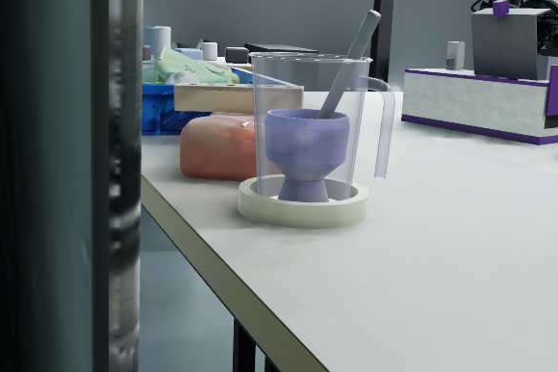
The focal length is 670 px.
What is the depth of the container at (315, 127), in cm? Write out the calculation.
True span: about 9.9 cm
Edges: (254, 127), (392, 127)
Apparent span = 392 - 254 = 138 px
Distance = focal length * true span / apparent span = 670 * 9.9 / 138 = 48.1 cm
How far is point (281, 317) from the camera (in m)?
0.316
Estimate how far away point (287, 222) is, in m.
0.458
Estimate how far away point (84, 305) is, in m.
0.389
